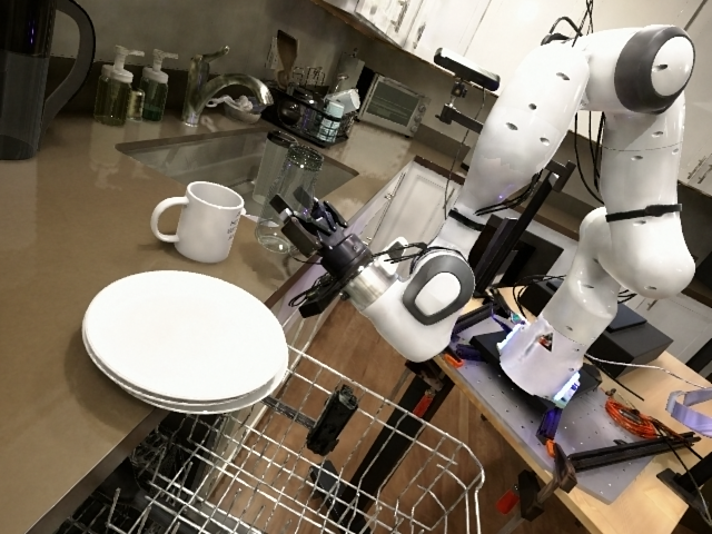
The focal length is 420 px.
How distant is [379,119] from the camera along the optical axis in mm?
2499

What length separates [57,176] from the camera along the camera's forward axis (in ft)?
2.18

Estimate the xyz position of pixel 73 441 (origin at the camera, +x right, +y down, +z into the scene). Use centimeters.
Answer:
(-23.0, 14.2, 34.1)

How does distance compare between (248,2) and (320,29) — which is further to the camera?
(320,29)

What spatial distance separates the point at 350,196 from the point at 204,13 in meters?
0.64

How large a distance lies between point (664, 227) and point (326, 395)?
1421 millimetres

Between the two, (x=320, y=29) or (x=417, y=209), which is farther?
(x=417, y=209)

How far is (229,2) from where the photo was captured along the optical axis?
123.5cm

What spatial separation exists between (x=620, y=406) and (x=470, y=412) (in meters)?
1.14

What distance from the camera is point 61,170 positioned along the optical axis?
0.68 m

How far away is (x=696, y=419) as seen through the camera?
831 millimetres

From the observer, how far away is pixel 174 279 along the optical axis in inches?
19.90

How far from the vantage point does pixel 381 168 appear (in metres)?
1.65

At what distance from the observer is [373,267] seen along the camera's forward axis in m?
0.64

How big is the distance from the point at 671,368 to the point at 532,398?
977 mm

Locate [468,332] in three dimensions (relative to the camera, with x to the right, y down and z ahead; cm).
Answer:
(28.7, 16.5, 106.1)
